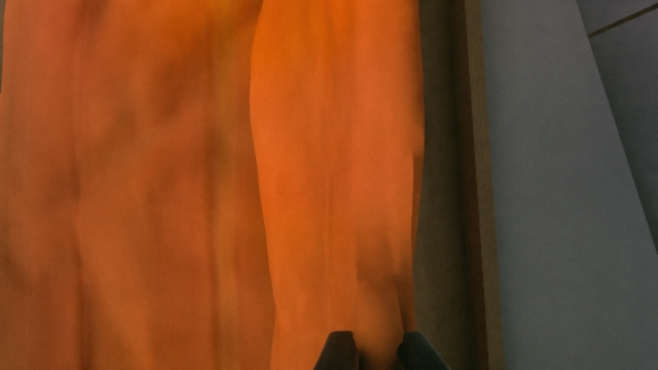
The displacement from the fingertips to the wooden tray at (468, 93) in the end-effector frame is 0.05m right, 0.03m up and 0.18m forward.
